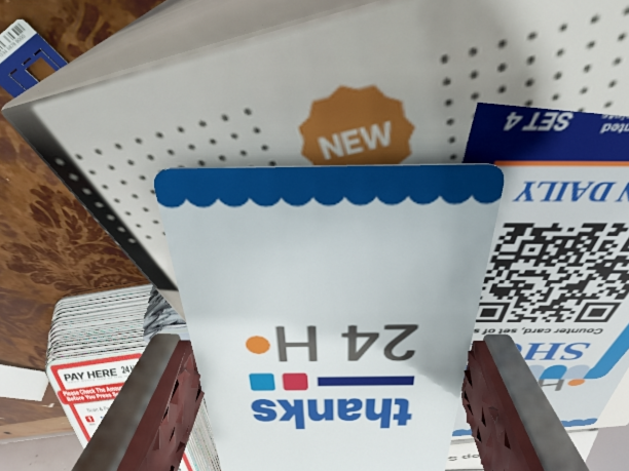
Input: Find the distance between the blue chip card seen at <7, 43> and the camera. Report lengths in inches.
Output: 9.2 inches.
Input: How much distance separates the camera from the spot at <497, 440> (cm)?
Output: 6.4 centimeters.
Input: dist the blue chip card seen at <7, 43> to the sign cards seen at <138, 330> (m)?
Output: 0.226 meters.
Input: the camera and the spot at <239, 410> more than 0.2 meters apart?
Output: No.
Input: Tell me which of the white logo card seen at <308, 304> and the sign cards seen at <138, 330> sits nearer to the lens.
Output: The white logo card.
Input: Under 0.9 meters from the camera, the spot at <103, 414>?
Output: Yes.
